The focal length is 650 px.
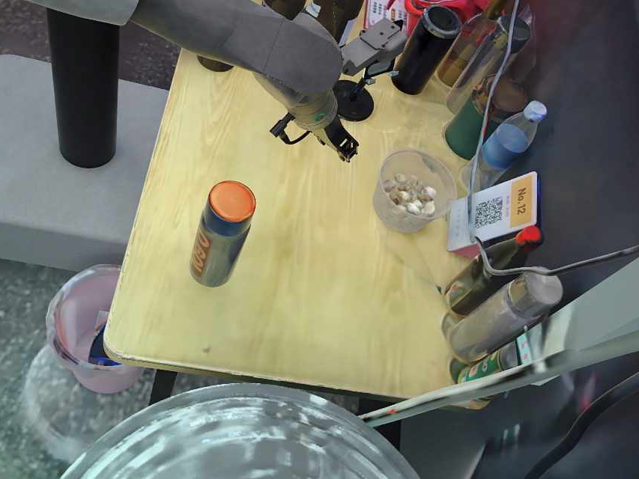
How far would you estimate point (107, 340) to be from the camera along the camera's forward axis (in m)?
0.890

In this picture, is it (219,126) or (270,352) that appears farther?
(219,126)

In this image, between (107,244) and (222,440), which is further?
(107,244)

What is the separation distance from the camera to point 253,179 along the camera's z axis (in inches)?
42.83

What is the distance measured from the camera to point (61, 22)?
3.811ft

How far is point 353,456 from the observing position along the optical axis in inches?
32.84

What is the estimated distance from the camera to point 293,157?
113.5 centimetres

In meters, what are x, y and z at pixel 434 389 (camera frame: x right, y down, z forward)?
(0.175, 0.230, 0.993)

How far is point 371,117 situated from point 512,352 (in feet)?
1.785

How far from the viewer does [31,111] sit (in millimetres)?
1567

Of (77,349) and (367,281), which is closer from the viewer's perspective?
(367,281)

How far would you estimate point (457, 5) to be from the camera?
1258 mm

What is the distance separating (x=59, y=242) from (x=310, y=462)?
3.066 feet

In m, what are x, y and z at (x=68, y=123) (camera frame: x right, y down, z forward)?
(-0.541, -0.250, 1.403)

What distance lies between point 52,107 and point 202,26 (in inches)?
45.94

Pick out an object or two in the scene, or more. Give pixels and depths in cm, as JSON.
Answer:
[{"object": "tumbler", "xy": [423, 67], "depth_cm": 122.6}, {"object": "grey bottle", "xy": [218, 258], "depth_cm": 88.6}]

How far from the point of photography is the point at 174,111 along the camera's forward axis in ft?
3.646

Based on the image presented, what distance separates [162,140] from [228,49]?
0.523 meters
